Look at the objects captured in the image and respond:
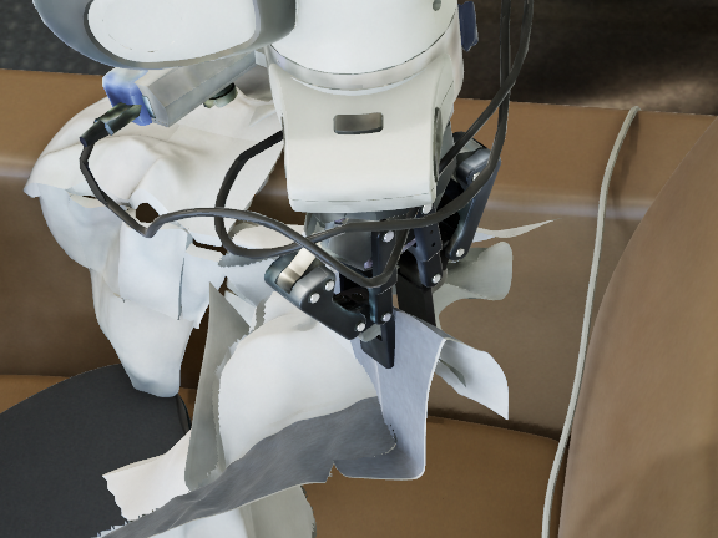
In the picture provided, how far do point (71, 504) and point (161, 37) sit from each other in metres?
0.950

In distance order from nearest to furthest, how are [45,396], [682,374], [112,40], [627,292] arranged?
1. [112,40]
2. [682,374]
3. [627,292]
4. [45,396]

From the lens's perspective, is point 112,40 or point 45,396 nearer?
point 112,40

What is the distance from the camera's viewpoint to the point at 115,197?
2.039 metres

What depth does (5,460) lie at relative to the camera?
6.918 ft

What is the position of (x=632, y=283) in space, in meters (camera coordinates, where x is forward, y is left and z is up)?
(1.989, -0.195, -0.010)

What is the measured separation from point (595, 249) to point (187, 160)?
0.305 meters

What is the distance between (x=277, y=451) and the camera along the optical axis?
4.886ft

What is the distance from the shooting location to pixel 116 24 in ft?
3.816

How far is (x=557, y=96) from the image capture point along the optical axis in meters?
3.064

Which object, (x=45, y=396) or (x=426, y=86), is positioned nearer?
(x=426, y=86)

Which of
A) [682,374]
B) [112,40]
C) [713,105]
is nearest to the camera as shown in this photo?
[112,40]

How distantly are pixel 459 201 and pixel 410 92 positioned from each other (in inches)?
2.02

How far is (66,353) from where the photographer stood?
2.271 meters

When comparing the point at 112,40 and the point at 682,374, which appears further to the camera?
the point at 682,374

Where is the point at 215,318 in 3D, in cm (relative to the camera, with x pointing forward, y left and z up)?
(163.0, 8.4, -2.9)

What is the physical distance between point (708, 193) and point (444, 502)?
41.4 centimetres

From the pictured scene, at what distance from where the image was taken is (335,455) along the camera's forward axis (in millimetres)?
1440

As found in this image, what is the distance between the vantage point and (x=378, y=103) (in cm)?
120.8

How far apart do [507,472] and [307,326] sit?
74.8cm

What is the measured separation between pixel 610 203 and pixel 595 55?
1.060m

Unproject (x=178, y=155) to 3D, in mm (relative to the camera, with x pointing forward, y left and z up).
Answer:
(2054, 132, 84)

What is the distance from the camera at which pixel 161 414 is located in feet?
6.950
